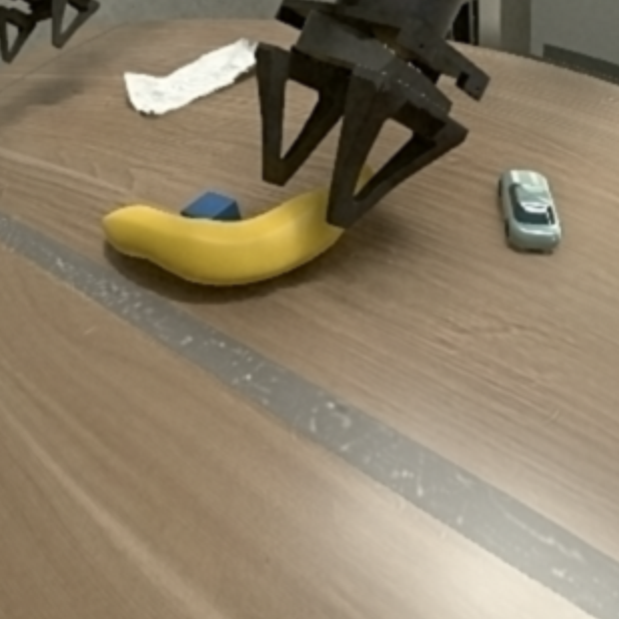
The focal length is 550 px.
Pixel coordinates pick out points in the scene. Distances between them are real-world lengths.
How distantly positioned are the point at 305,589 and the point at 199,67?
0.571 metres

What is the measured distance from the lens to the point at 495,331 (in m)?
0.258

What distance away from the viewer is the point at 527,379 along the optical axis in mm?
236

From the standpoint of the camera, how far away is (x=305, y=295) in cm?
29.4

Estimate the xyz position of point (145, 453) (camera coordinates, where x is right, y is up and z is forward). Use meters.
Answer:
(-0.075, -0.064, 0.237)

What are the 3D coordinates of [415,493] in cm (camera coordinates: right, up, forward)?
(4.2, -7.1, 20.5)

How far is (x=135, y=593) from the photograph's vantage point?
190 millimetres

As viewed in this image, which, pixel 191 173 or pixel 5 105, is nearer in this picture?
pixel 191 173

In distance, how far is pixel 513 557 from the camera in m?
0.180

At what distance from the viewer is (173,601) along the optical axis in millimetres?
186

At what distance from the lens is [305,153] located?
12.23 inches

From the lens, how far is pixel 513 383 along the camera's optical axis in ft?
0.772

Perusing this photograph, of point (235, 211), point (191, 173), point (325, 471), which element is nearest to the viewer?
point (325, 471)

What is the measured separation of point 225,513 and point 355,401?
75mm

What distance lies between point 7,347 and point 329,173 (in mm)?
242

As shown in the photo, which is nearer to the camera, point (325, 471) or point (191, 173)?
point (325, 471)

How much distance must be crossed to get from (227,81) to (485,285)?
37.8 cm

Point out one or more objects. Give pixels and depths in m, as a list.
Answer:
- toy car (527, 203): 0.294 m
- yellow toy banana (173, 235): 0.292 m
- crumpled white sheet (145, 93): 0.560 m
